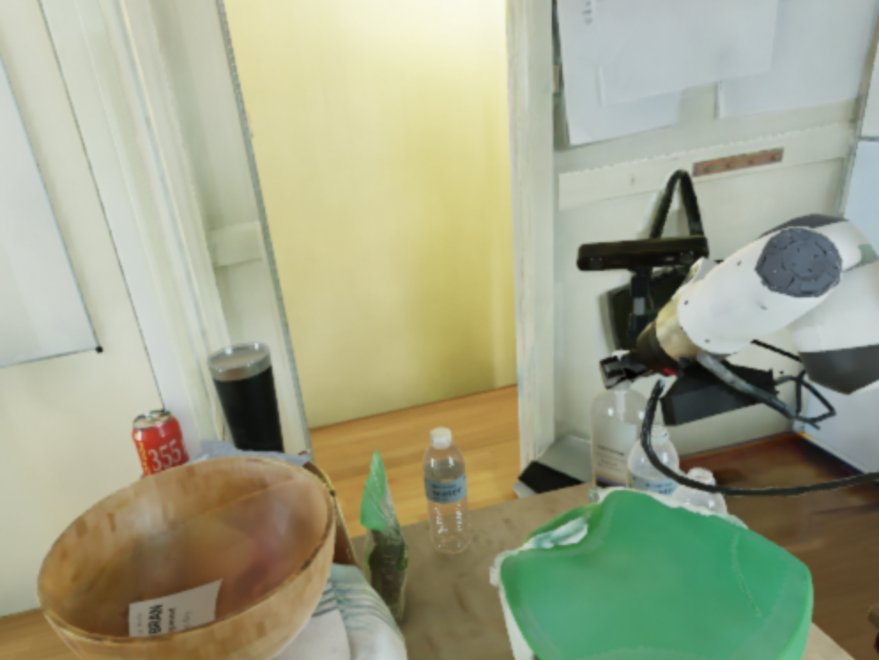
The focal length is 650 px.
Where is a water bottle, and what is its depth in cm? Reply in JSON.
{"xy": [457, 528], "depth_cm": 94.4}
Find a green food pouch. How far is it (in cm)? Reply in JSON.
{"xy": [389, 542], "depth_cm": 79.3}
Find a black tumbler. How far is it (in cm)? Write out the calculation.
Location: (243, 400)
Edges: (224, 414), (277, 402)
Size in pixels = √((277 − 224)² + (414 − 402)²) = 54 px
Real size ≈ 7.7 cm
Depth = focal length × real size ÷ size in pixels = 650 × 7.7 ÷ 54 = 92.7 cm
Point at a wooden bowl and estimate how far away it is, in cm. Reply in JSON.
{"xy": [262, 547], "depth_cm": 73.1}
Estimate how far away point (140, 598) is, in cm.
69.0
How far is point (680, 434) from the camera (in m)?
2.558
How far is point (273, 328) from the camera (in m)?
2.071
